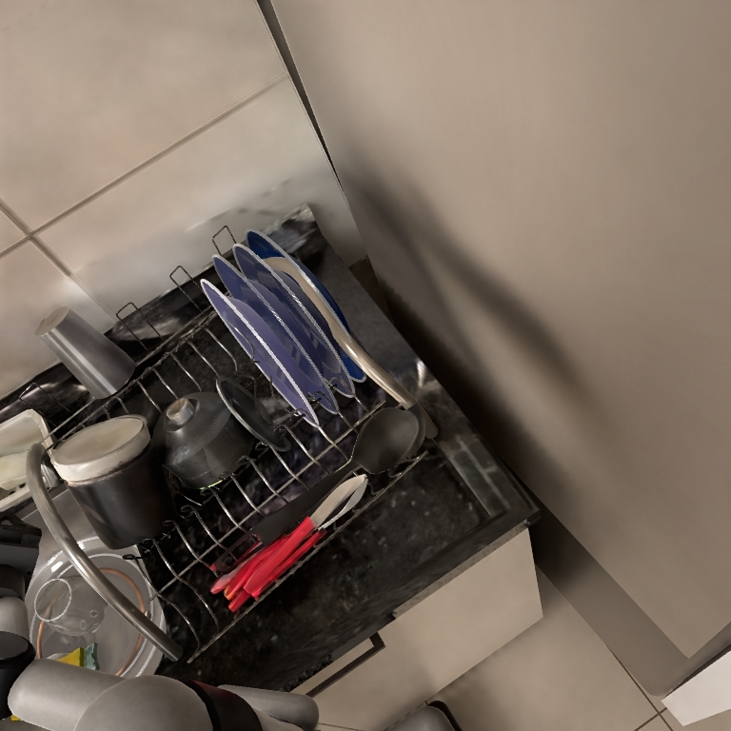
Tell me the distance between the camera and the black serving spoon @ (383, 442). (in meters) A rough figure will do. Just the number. 0.89
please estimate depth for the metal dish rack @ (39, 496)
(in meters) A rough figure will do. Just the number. 0.82
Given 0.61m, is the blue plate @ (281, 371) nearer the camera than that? nope
